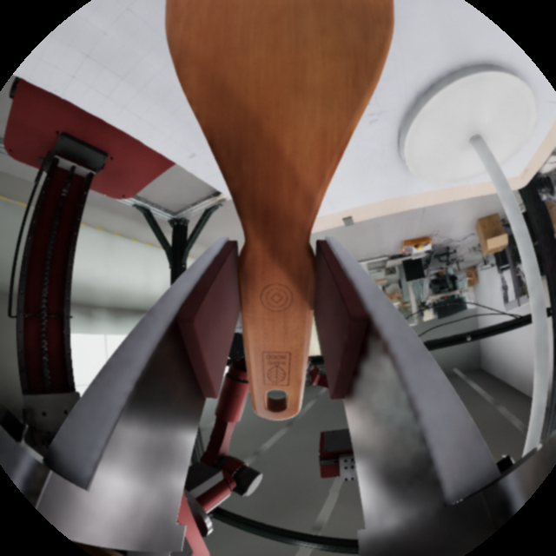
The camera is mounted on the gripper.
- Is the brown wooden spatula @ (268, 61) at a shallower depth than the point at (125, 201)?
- yes
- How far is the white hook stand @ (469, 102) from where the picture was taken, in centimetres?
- 11.9 centimetres
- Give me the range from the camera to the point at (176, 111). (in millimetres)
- 150 millimetres
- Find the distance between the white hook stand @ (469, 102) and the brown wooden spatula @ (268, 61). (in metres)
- 0.230 metres
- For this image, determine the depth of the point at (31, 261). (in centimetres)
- 30.8 centimetres
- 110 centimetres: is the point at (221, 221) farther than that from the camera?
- yes
